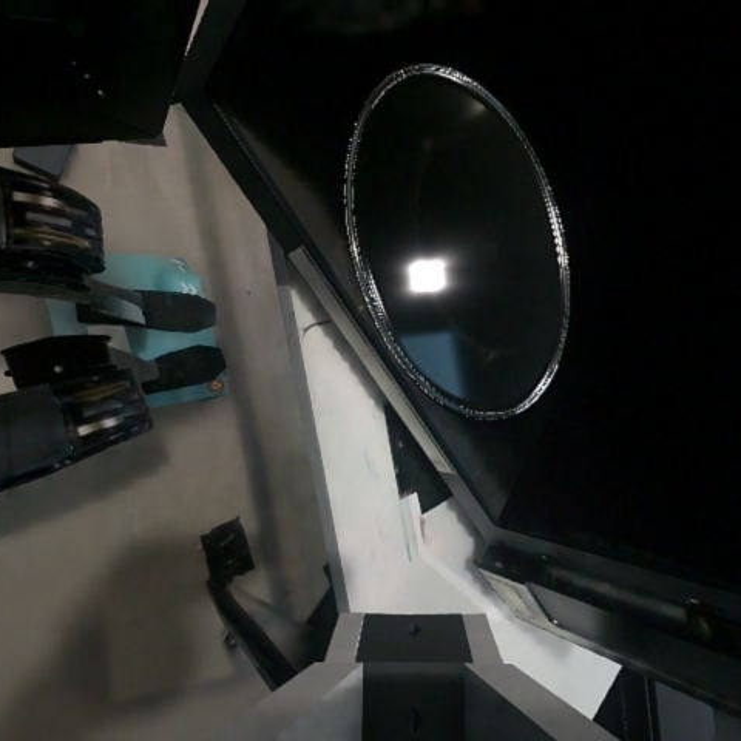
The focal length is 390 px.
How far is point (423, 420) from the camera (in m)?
0.354
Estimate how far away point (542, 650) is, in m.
0.569
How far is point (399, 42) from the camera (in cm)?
36.3
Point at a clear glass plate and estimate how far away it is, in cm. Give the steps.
Location: (454, 318)
Endpoints: (413, 66), (501, 418)
Apparent size = sqrt((501 - 413)^2 + (418 - 66)^2) = 363 px
Physical size ≈ 36.1 cm
Distance = focal length * physical size / apparent size = 390 * 36.1 / 363 = 38.8 cm
